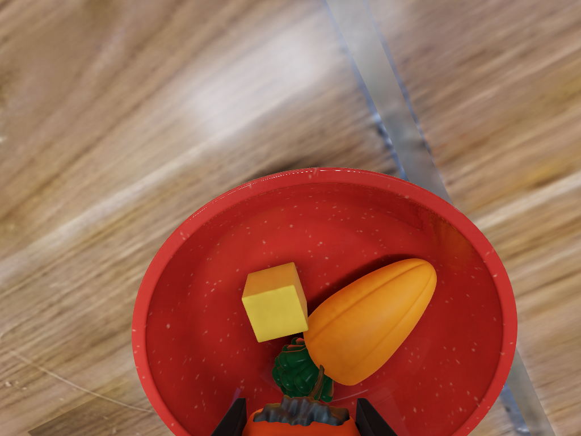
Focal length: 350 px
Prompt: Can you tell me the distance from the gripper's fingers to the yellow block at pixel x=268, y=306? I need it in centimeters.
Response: Distance from the claw tips to the yellow block at pixel x=268, y=306 is estimated at 5.4 cm.

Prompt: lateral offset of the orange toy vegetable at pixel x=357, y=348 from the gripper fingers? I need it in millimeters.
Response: Measured left/right from the fingertips, the orange toy vegetable at pixel x=357, y=348 sits 27 mm to the right.

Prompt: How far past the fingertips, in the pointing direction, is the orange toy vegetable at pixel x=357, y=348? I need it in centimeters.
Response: Moving straight along its axis, the tool tip reaches the level of the orange toy vegetable at pixel x=357, y=348 after 3.6 cm.

